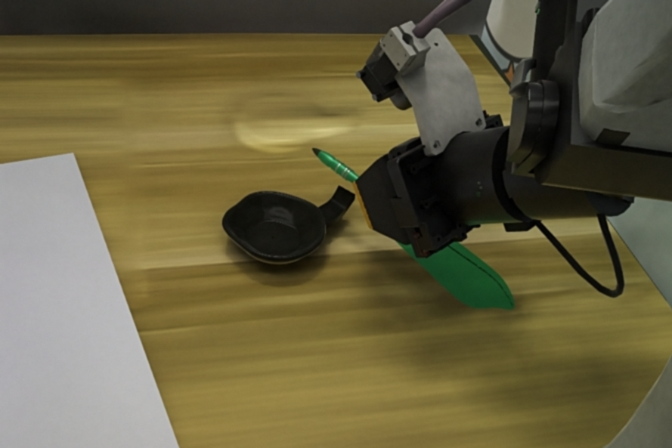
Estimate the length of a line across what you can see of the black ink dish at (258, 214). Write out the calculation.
True span ≈ 8.4 cm
Edges: (224, 231), (336, 222)
Apparent span = √((336 - 224)² + (231 - 222)²) = 112 px
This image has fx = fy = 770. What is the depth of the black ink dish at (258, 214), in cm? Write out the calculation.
Depth = focal length × true span / apparent span = 770 × 8.4 / 112 = 57.8 cm
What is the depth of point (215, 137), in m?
0.668
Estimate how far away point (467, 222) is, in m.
0.472
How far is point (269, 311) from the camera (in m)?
0.514
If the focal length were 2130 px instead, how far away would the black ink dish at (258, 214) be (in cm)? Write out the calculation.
Depth = focal length × true span / apparent span = 2130 × 8.4 / 112 = 159.8 cm
